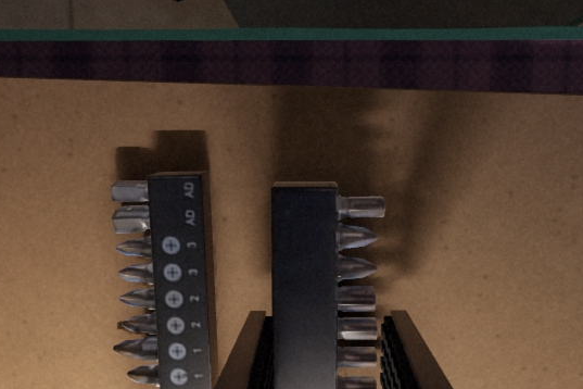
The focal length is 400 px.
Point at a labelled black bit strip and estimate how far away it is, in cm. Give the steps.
Location: (197, 334)
Opposite edges: (119, 300), (214, 296)
Size in the image = sqrt((214 - 119)^2 + (300 - 296)^2) = 95 px
Physical size: about 3.0 cm
Depth = focal length * physical size / size in the image = 400 * 3.0 / 95 = 12.6 cm
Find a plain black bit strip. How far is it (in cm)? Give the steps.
Location: (303, 339)
Opposite edges: (271, 303), (375, 303)
Size in the image = 375 - 271 = 104 px
Physical size: about 2.7 cm
Depth = focal length * physical size / size in the image = 400 * 2.7 / 104 = 10.4 cm
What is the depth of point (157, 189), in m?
0.121
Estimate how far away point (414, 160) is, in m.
0.130
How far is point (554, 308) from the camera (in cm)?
13.5
